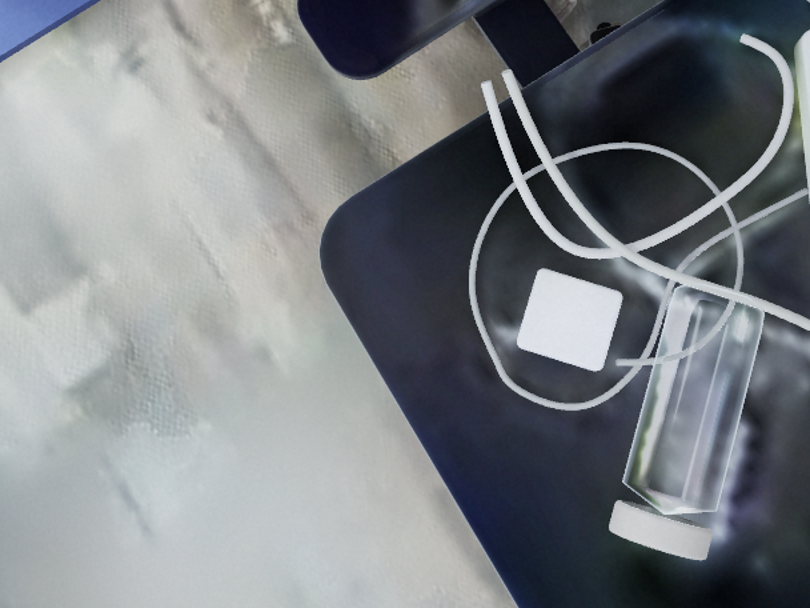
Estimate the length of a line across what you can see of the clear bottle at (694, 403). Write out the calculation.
Physical size: about 6.3 cm
Edges: (646, 391), (740, 415)
Apparent size = sqrt((740 - 646)^2 + (415 - 391)^2) = 97 px
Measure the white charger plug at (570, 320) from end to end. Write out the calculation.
Physical size: about 6.1 cm
Edges: (526, 306), (612, 333)
Apparent size = sqrt((612 - 526)^2 + (333 - 306)^2) = 90 px
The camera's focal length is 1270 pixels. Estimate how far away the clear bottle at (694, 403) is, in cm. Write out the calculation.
Depth = focal length * physical size / apparent size = 1270 * 6.3 / 97 = 82.5 cm
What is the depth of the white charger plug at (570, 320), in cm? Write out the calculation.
Depth = focal length * physical size / apparent size = 1270 * 6.1 / 90 = 86.1 cm
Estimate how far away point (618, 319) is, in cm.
88.5
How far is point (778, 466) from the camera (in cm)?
86.6
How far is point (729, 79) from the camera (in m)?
0.92
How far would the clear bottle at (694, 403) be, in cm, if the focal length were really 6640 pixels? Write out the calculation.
Depth = focal length * physical size / apparent size = 6640 * 6.3 / 97 = 431.3 cm
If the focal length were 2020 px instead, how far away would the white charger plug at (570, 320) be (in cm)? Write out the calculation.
Depth = focal length * physical size / apparent size = 2020 * 6.1 / 90 = 136.9 cm
